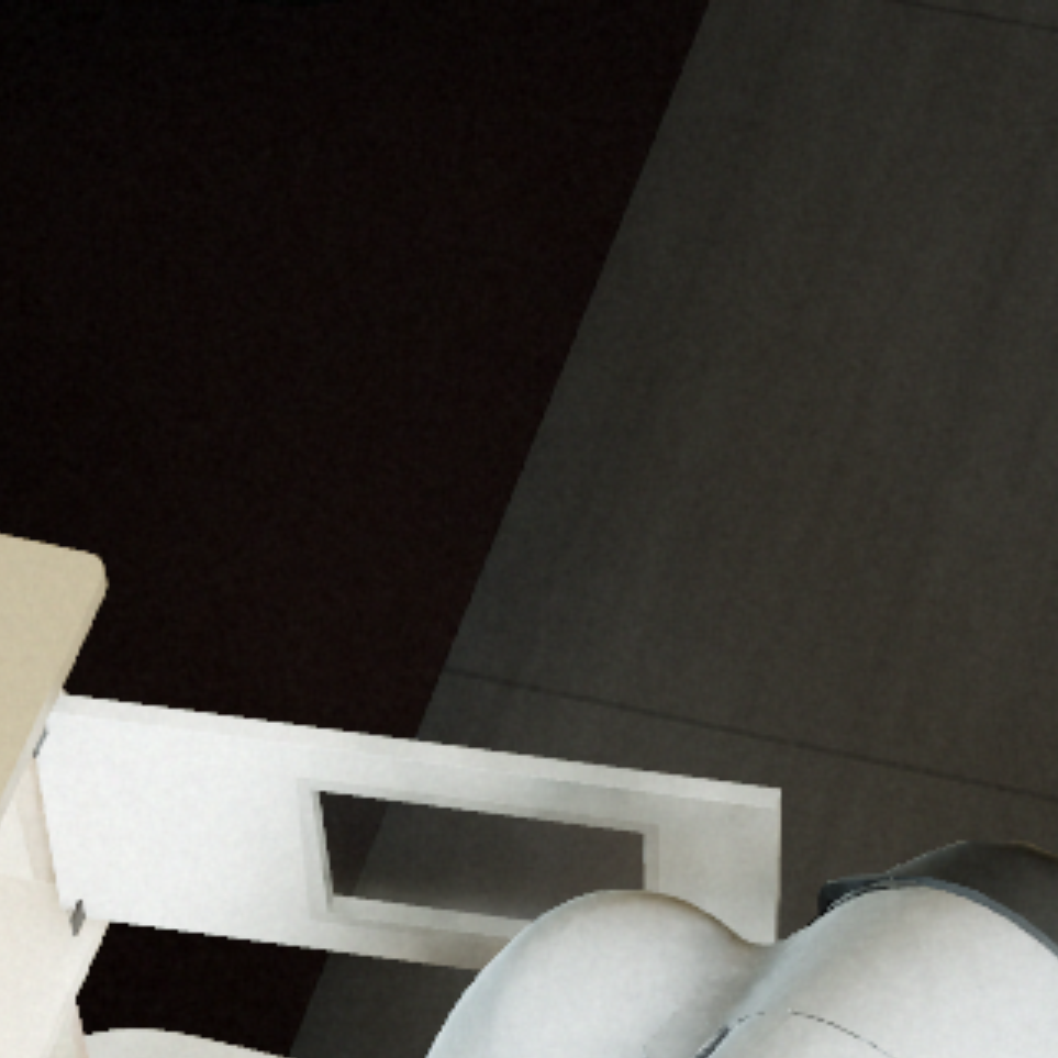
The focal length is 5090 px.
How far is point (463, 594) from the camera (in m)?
3.026
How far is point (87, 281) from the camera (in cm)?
318.2
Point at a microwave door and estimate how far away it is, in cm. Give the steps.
Position in the image: (390, 865)
Edge pixels: (43, 802), (777, 899)
Size in pixels = √((777 - 43)² + (899 - 802)²) = 740 px
Actual size ≈ 26.9 cm
Distance from the camera = focal length × actual size / size in pixels = 5090 × 26.9 / 740 = 185.0 cm
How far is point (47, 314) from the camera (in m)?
3.167
